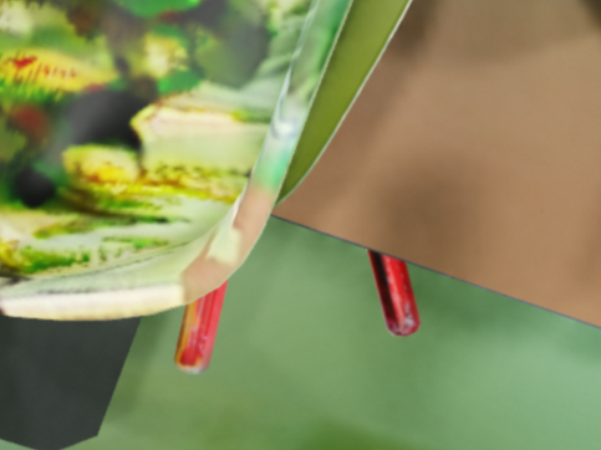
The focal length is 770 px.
Q1. does the camera sit more than 80 millimeters from the point at (378, 45)
Options: Yes | No
A1. Yes

Q2. the depth at the point at (438, 230)?
Options: 226 millimeters | 121 millimeters
A2. 226 millimeters

Q3. What depth would a depth sensor at the camera report for the point at (451, 194)?
Options: 222 millimeters | 48 millimeters | 133 millimeters | 80 millimeters
A3. 222 millimeters

Q4. What's the camera depth reading for the point at (360, 143)?
Options: 467 millimeters | 1018 millimeters | 214 millimeters | 2218 millimeters
A4. 214 millimeters

Q5. What distance is there between the point at (360, 143) and the point at (451, 194)?
Options: 14 millimeters | 31 millimeters
A5. 31 millimeters

Q6. closer to camera: the point at (18, 361) or the point at (182, 170)?
Options: the point at (18, 361) | the point at (182, 170)
A6. the point at (182, 170)

Q7. If I'm looking through this camera, how far away is the point at (183, 153)?
Options: 29 millimeters | 61 millimeters | 128 millimeters | 14 millimeters
A7. 128 millimeters

Q8. Find the distance between the point at (182, 170) and the point at (378, 45).
Options: 9 millimeters | 81 millimeters | 39 millimeters | 19 millimeters
A8. 39 millimeters

